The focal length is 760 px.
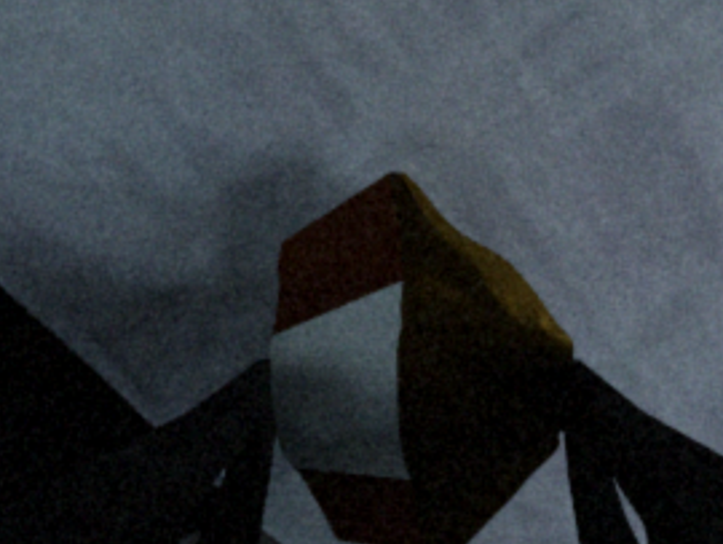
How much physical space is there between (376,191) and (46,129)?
0.12 meters

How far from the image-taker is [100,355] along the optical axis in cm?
26.4

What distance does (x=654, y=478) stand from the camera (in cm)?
10.4

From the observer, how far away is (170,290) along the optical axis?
0.812 ft

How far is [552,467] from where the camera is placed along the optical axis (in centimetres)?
27.6

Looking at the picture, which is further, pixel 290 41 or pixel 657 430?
pixel 290 41

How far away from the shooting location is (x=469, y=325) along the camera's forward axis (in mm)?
157

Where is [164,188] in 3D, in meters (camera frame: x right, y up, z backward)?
(-0.055, 0.023, -0.227)

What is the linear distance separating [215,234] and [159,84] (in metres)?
0.04

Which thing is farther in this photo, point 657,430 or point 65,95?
point 65,95

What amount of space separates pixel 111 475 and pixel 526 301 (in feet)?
0.28

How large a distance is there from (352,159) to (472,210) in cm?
3.8

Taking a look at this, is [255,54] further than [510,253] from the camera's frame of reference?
No

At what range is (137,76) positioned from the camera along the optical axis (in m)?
0.21

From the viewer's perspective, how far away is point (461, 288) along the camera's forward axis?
15.3 centimetres

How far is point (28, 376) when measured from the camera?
0.65 metres

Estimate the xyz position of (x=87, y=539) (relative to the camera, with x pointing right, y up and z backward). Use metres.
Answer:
(-0.033, -0.033, -0.095)
